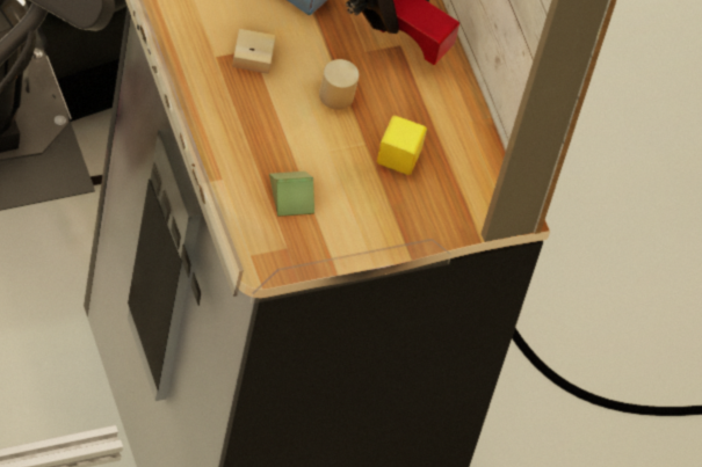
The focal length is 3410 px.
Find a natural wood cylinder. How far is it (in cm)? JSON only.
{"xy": [342, 86], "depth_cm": 267.1}
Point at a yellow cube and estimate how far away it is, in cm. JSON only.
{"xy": [398, 151], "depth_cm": 264.5}
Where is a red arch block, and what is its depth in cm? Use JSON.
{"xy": [420, 14], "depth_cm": 269.7}
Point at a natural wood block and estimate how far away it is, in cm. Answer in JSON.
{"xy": [246, 57], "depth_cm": 269.5}
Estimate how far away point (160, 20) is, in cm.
272.4
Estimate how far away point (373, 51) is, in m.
2.734
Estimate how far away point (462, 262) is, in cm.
264.5
